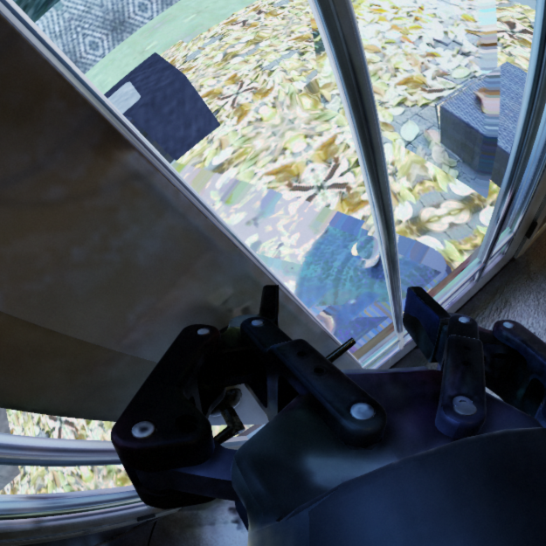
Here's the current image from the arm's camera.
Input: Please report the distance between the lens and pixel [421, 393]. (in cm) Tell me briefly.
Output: It's roughly 8.4 cm from the lens.
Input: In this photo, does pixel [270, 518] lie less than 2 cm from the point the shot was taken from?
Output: nope
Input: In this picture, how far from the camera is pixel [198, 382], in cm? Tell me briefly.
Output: The camera is 11.7 cm from pixel [198, 382].
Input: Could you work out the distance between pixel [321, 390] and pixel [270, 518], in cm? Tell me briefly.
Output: Somewhere around 3.4 cm.
